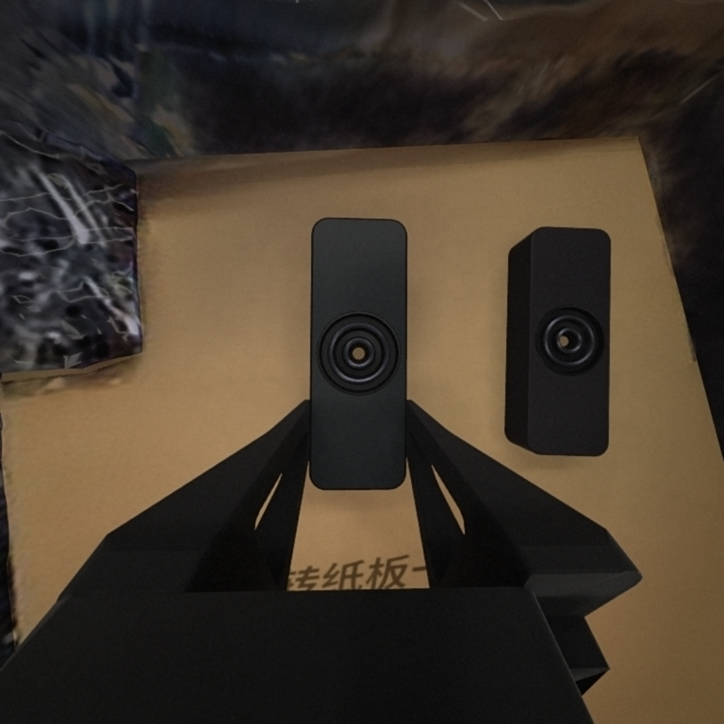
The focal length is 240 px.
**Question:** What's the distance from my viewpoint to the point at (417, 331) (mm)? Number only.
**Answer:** 150

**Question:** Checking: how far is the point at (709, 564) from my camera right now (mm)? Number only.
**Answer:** 148

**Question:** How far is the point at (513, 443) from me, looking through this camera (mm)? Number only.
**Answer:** 146

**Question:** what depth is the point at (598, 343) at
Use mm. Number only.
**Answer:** 132

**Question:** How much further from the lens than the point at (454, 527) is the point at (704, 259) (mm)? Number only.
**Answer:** 67

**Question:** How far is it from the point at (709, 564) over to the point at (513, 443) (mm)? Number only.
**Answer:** 142

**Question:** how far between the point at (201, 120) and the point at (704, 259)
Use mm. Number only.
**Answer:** 316

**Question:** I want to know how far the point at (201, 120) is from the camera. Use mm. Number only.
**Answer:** 139

